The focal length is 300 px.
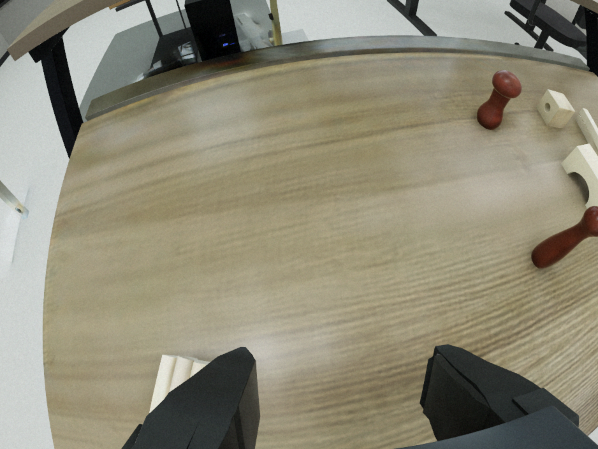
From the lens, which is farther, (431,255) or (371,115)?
(371,115)

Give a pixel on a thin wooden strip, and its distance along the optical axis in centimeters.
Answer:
[594,130], 20.3 centimeters

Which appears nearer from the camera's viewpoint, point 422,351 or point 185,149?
point 422,351

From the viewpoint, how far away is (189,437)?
0.040 meters

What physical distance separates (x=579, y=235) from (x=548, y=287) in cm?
5.5

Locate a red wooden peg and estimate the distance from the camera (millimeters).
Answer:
[488, 115], 212 millimeters

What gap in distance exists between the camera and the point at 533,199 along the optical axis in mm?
191

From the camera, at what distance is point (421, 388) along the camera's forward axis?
0.143 metres

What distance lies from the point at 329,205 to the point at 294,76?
146mm

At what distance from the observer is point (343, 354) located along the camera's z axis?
0.512 ft

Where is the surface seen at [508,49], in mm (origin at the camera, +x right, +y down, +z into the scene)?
(294, -248, 294)

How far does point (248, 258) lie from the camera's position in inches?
7.27

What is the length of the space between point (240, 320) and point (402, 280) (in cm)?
10.1

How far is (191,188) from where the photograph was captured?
0.692 feet

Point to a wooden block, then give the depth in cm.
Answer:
(554, 114), 21.1 cm

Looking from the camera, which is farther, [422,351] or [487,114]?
[487,114]

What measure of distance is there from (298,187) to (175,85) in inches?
7.63

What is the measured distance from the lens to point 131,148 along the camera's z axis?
236 mm

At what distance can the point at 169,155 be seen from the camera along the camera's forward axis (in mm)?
227

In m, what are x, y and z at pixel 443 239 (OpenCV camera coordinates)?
(0.096, 0.010, 0.182)
